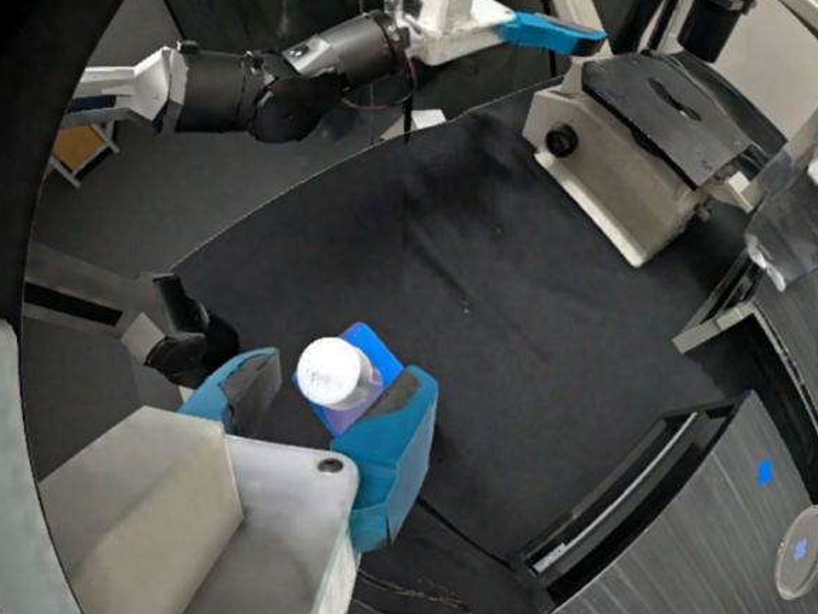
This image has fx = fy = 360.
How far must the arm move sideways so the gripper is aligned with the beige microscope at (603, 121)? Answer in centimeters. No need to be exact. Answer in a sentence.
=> Lining my fingers up with the beige microscope at (603, 121) takes a sideways move of 23 centimetres right.
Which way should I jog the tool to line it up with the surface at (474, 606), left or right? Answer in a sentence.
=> The surface at (474, 606) lies to the gripper's right.
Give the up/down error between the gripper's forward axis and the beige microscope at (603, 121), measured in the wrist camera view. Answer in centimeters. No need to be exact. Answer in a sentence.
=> In the wrist camera image, the vertical offset of the beige microscope at (603, 121) from the gripper's pointing line is 21 centimetres up.
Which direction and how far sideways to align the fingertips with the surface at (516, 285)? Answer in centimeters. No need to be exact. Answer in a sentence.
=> Taken left-right from the claw, the surface at (516, 285) is located 13 centimetres right.
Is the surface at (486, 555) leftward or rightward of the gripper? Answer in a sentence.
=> With the gripper as reference, the surface at (486, 555) sits to the right.
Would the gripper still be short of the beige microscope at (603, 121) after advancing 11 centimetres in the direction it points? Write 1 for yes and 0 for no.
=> 1
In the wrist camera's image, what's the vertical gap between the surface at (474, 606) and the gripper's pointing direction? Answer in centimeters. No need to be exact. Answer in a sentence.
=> The up/down move of the end effector in its own frame that lines it up with the surface at (474, 606) is 29 centimetres down.
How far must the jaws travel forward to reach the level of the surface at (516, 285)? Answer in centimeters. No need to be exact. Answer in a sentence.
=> Along the tool axis, the surface at (516, 285) sits beyond the tool tip by 24 centimetres.
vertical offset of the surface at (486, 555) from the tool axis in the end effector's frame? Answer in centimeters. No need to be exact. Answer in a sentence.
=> The up/down move of the end effector in its own frame that lines it up with the surface at (486, 555) is 24 centimetres down.
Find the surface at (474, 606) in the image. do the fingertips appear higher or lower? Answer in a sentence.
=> In the image, the fingertips appear higher than the surface at (474, 606).
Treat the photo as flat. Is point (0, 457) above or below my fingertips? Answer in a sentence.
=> In the photo, point (0, 457) is below the fingertips.
